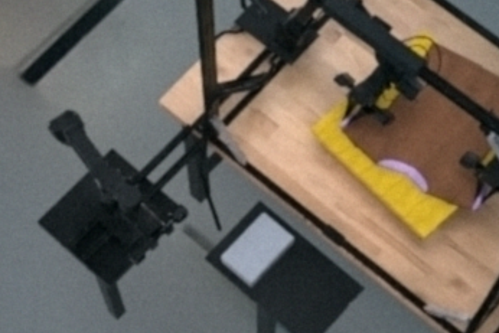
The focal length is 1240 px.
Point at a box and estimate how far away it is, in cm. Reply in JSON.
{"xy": [258, 238], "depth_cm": 327.2}
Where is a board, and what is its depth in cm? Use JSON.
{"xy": [405, 192], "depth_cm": 323.0}
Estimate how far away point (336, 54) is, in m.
3.49
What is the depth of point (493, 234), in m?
3.30
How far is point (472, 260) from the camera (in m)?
3.27
